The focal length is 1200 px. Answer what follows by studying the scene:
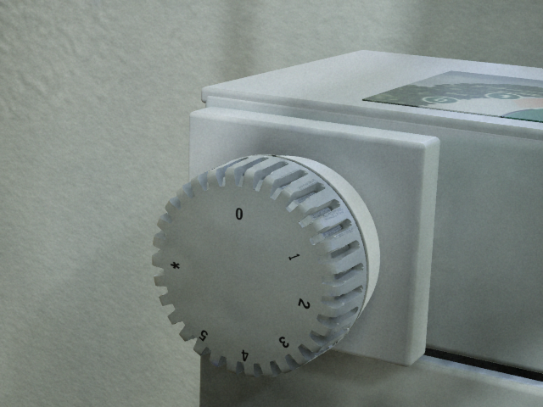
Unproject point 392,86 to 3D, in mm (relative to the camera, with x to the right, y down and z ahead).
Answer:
(39, -38, 385)

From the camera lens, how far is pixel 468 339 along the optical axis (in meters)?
0.34

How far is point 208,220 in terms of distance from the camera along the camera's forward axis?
0.33 m

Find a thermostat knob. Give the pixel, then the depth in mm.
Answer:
(290, 288), 317 mm

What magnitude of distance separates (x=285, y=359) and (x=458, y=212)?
6.5cm

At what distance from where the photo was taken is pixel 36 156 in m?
0.57

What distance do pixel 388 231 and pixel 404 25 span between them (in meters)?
0.15

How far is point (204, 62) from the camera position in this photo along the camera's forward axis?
514 mm

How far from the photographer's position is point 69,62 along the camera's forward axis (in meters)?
0.55

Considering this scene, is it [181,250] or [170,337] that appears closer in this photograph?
[181,250]

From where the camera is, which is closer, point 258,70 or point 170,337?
point 258,70

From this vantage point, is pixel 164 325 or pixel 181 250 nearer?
pixel 181 250

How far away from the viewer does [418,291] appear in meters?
0.34

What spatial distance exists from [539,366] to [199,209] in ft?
0.34

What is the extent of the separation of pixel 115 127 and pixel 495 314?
0.832 feet

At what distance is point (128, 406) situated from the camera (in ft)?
1.89

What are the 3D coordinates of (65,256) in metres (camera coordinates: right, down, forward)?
(-0.099, 0.025, 0.576)

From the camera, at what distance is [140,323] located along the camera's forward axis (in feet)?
1.84
